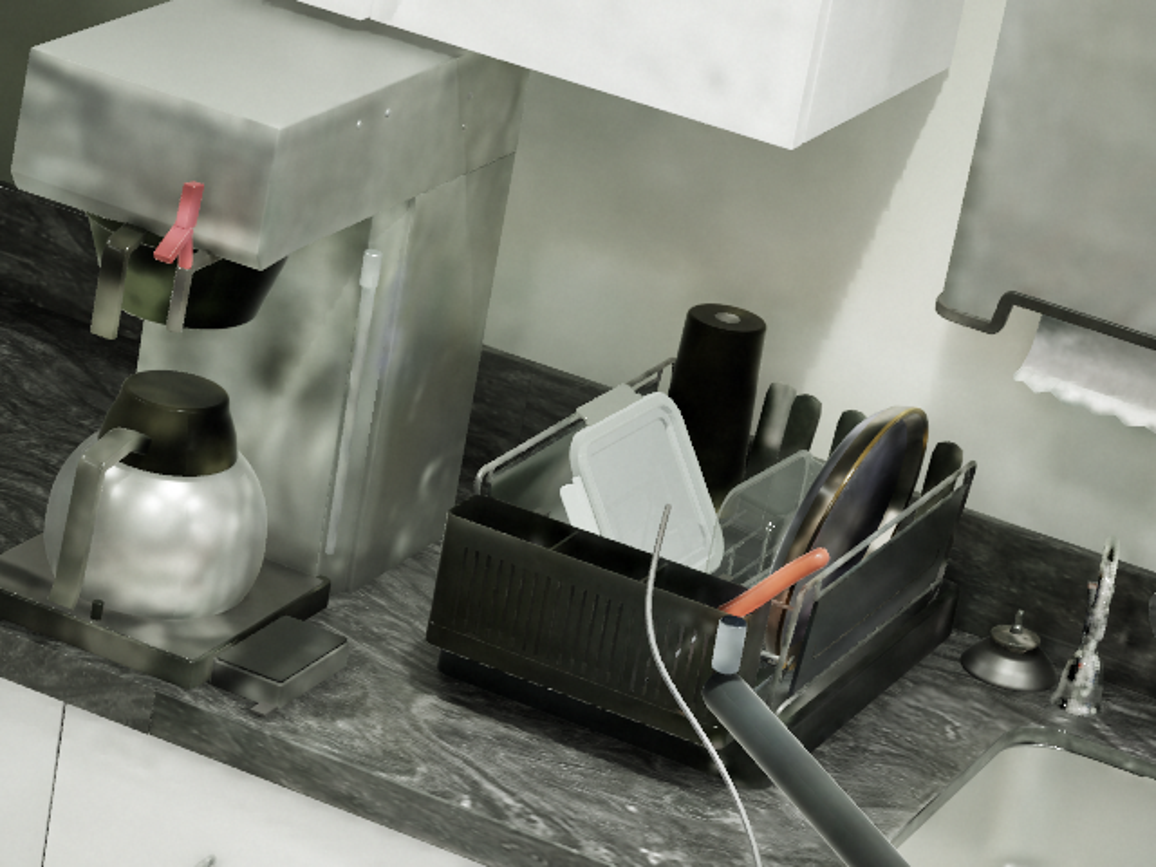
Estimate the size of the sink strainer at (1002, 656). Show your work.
Physical size: about 5.6 cm
Endpoints: (989, 634), (1024, 691)
Size in pixels = sqrt((1024 - 989)^2 + (691 - 634)^2) = 67 px
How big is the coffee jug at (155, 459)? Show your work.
Physical size: about 19.1 cm
Endpoints: (155, 370), (155, 617)
Size in pixels = 617 - 370 = 247 px
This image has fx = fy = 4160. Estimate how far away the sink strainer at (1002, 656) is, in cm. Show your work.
Distance from the camera = focal length * physical size / size in pixels = 4160 * 5.6 / 67 = 347.7 cm
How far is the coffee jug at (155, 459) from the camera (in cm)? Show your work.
Distance from the camera = focal length * physical size / size in pixels = 4160 * 19.1 / 247 = 321.7 cm
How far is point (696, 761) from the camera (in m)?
3.15
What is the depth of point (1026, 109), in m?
3.16
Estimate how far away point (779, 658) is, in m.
3.11
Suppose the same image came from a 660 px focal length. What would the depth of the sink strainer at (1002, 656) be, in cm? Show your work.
Distance from the camera = focal length * physical size / size in pixels = 660 * 5.6 / 67 = 55.2 cm
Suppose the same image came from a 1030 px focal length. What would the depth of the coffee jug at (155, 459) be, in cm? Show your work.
Distance from the camera = focal length * physical size / size in pixels = 1030 * 19.1 / 247 = 79.6 cm
